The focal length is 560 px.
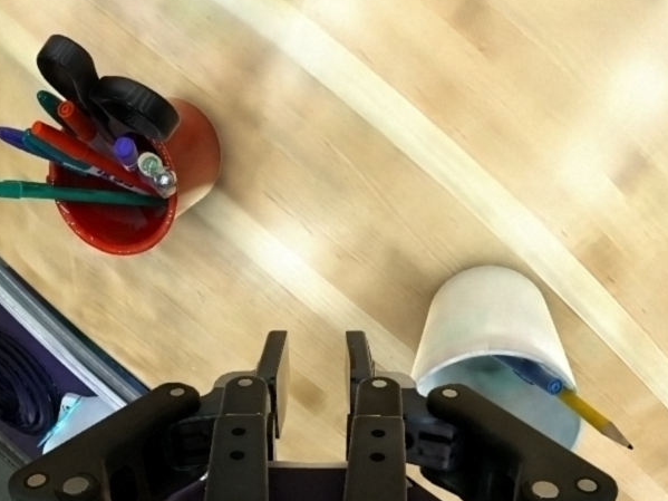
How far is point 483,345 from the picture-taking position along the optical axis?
264 millimetres

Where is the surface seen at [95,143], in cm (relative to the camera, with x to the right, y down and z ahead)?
(-12.8, -5.9, 28.3)

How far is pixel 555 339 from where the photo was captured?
0.292 meters

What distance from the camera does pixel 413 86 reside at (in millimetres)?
330

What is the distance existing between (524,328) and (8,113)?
41.3 centimetres

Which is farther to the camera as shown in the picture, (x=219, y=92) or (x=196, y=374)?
(x=196, y=374)

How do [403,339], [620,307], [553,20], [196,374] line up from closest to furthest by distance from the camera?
1. [553,20]
2. [620,307]
3. [403,339]
4. [196,374]

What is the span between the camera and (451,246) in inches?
14.38

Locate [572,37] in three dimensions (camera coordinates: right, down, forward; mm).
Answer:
(140, -126, 296)

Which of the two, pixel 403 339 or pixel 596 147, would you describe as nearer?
pixel 596 147

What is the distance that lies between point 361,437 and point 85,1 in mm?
368

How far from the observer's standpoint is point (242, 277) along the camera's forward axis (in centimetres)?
41.0

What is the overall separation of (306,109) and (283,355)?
213 millimetres

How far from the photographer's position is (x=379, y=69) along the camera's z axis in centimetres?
33.0

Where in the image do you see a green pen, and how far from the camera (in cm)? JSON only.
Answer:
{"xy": [47, 192], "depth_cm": 30.5}

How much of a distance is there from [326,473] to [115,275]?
1.207 feet

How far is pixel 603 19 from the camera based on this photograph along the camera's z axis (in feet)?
0.942

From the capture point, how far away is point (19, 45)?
373 mm

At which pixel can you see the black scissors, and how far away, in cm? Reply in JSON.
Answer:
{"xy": [112, 116], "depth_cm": 24.1}
